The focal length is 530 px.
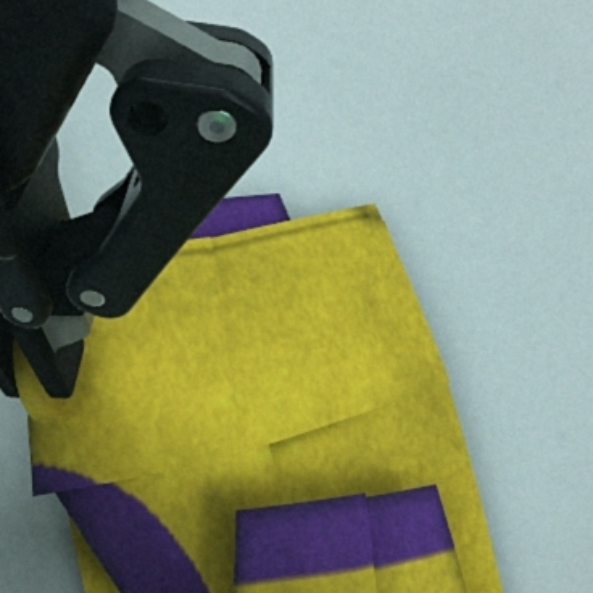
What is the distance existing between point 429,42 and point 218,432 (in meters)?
0.24

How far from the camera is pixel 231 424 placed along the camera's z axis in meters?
0.17

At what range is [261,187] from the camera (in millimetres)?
232

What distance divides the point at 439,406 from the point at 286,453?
2.32 inches

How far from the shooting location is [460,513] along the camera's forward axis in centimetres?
17.5

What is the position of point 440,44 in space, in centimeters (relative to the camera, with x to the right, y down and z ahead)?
(8.6, -14.7, 27.8)

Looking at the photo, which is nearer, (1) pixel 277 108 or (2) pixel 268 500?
(2) pixel 268 500

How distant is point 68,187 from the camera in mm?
226

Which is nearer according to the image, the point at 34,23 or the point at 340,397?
the point at 34,23

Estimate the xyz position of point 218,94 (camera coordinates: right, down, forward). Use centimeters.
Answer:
(-1.0, -2.8, 6.8)

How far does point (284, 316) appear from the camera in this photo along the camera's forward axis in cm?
18.6

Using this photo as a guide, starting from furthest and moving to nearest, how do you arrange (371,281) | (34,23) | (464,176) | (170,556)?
1. (464,176)
2. (371,281)
3. (170,556)
4. (34,23)

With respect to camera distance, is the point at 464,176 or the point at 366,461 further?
the point at 464,176

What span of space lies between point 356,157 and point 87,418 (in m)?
0.17

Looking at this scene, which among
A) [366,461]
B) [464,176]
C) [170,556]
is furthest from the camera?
[464,176]

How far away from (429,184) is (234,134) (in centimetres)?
18.4

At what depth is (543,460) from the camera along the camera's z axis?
19.8 cm

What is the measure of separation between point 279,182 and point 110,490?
0.15m

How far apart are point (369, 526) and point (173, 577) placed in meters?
0.07

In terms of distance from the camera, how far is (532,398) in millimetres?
207

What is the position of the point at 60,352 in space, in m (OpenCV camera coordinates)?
(-0.062, 0.014, 0.129)

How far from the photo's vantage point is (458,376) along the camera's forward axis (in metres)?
0.21

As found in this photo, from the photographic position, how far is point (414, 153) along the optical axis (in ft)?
0.81
